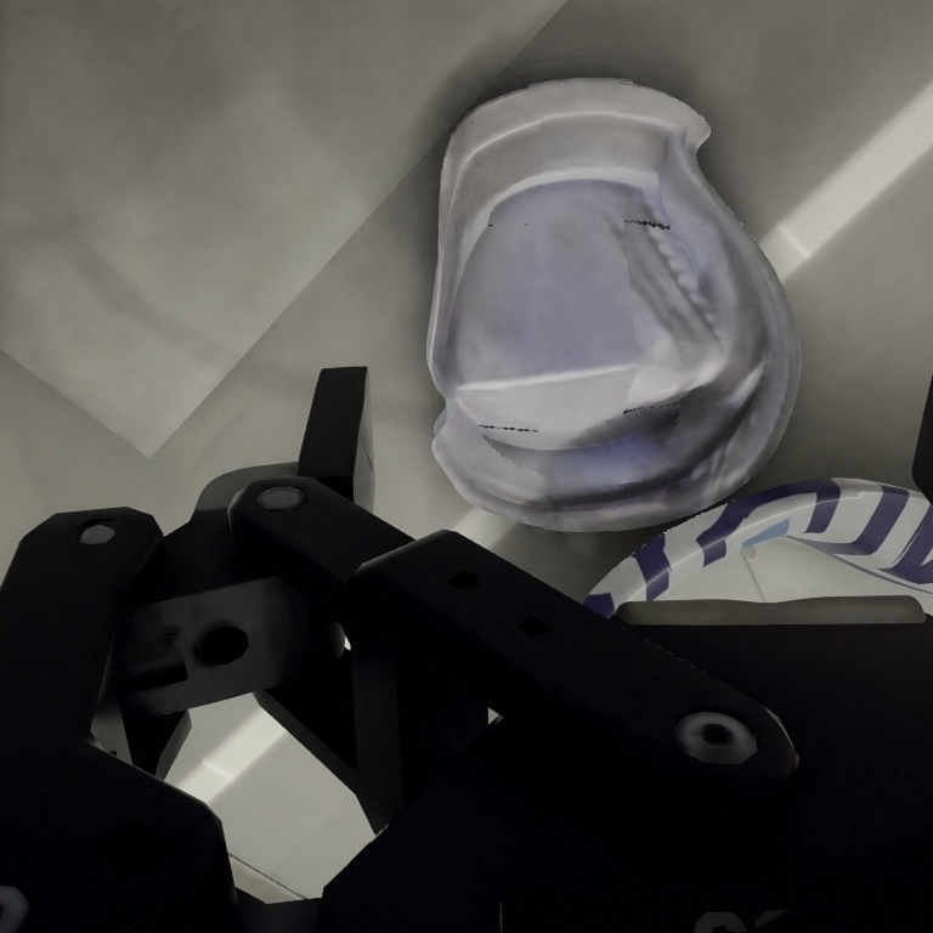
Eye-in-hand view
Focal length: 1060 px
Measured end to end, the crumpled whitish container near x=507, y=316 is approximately 3.7 inches.
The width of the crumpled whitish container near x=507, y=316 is 2.6 inches.
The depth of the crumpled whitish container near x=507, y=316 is 7.9 inches.
